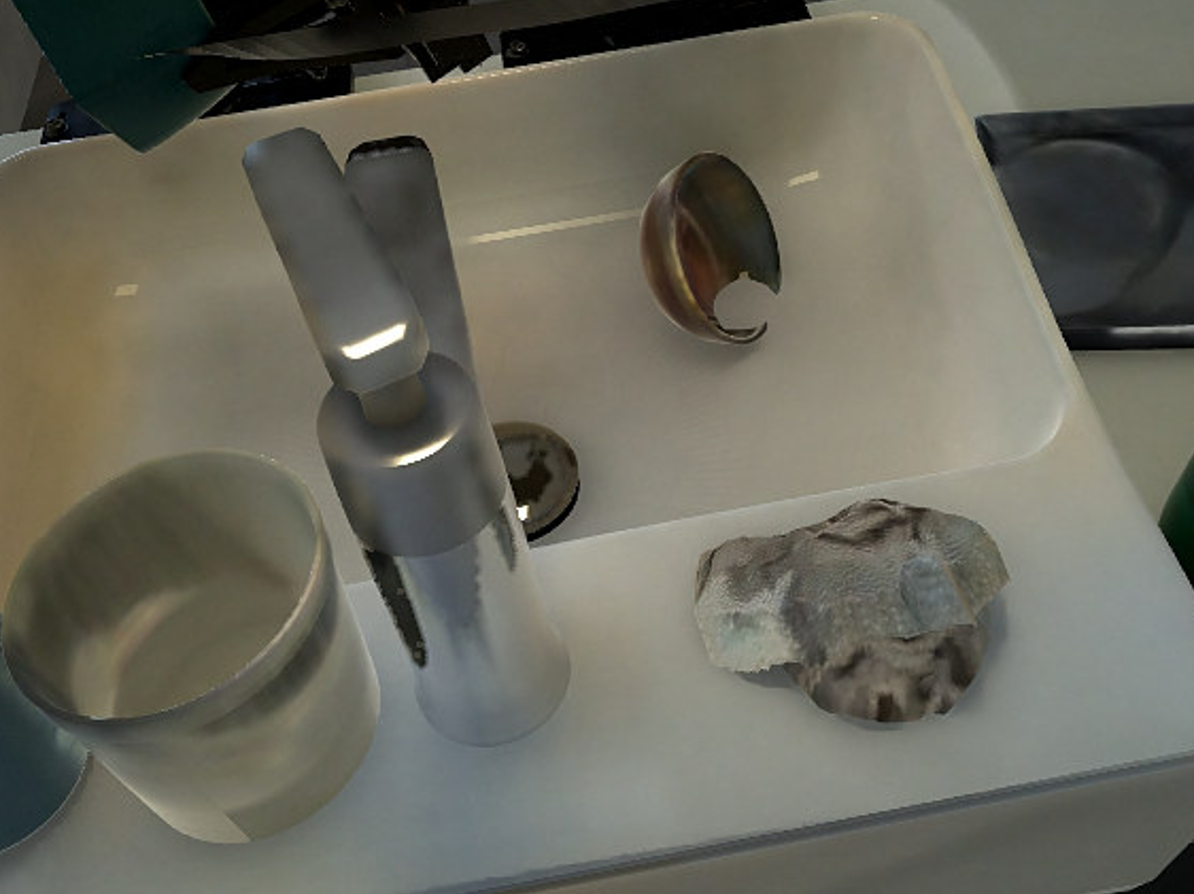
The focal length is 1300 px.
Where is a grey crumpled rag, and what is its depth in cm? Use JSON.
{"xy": [889, 608], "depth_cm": 39.9}
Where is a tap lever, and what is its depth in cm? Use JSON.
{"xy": [315, 215], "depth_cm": 34.0}
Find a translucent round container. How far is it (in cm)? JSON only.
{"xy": [185, 604], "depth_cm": 43.8}
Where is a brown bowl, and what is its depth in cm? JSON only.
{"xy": [708, 243], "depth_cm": 67.6}
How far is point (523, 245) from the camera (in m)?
0.706
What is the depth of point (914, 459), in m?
0.587
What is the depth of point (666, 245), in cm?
60.2
